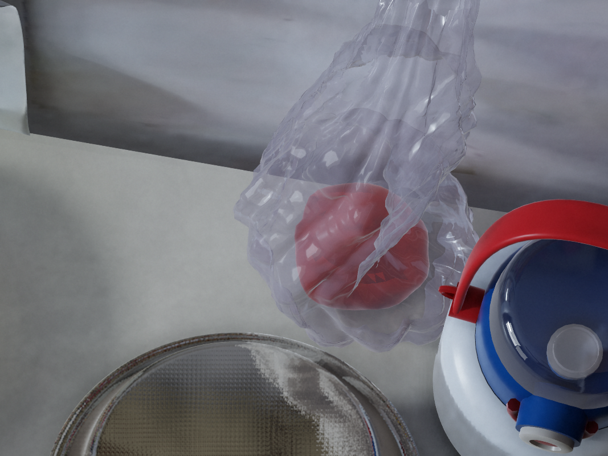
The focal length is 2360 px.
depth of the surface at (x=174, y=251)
About 1093 mm
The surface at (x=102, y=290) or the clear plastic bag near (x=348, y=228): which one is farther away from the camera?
The surface at (x=102, y=290)
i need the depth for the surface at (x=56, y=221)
About 1097 mm
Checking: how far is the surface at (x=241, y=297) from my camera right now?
About 1087 mm
